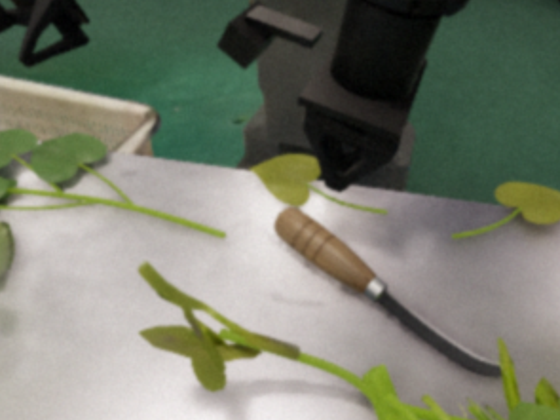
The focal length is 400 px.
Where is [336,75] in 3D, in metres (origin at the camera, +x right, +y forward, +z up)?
(0.038, 0.251, 0.086)

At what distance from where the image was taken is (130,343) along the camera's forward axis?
0.895 ft

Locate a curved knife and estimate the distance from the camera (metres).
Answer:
[319,246], 0.289 metres

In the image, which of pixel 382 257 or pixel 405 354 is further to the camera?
pixel 382 257

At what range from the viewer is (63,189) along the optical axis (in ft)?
1.24

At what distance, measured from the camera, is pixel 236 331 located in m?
0.21

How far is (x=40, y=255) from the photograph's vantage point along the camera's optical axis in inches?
12.84

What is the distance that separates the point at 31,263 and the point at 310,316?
21.2 cm

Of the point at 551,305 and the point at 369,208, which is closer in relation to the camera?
the point at 551,305

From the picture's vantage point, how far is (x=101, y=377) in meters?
0.26

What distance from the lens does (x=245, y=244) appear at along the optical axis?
12.82 inches

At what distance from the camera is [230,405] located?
242mm

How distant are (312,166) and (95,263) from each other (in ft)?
0.62

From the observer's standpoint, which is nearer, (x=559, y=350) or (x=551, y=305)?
(x=559, y=350)

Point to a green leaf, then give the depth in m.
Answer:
(285, 177), 0.364 m

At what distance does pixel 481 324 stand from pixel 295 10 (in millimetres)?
600

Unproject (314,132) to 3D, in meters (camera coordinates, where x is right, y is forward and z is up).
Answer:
(0.025, 0.274, 0.053)

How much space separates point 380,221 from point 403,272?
0.175 feet

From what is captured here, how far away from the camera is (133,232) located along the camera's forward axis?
1.111 feet
